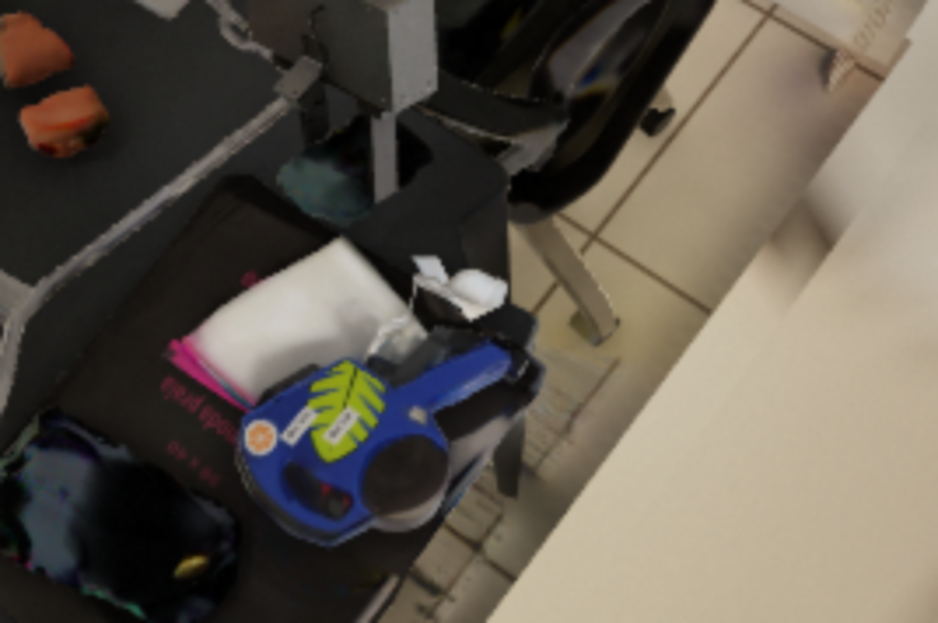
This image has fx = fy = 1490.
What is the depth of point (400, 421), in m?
1.148
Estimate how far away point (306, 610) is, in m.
1.134
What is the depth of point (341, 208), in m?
1.161
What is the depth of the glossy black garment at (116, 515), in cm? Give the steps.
Actual size: about 11.1 cm
Opposite edges: (76, 587), (147, 462)
Size in pixels = sqrt((147 - 76)^2 + (587 - 462)^2) = 144 px
Depth = focal length * actual size / size in pixels = 1490 * 11.1 / 144 = 114.9 cm
